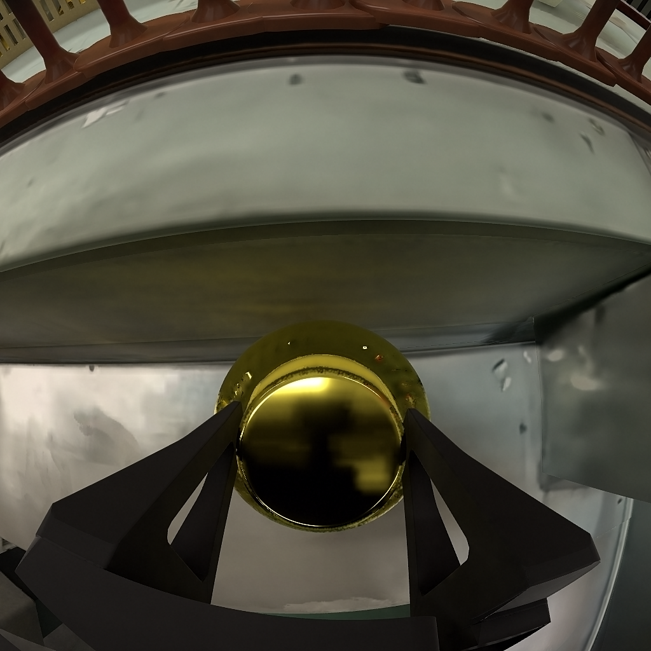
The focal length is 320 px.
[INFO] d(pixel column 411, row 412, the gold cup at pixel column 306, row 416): 37 millimeters.
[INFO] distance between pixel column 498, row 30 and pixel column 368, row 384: 183 millimeters.
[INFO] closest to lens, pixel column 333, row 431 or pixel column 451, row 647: Pixel column 451, row 647.
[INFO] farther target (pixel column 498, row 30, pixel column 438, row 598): Pixel column 498, row 30.
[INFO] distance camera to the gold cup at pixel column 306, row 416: 87 millimeters.
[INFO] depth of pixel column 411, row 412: 102 millimeters.
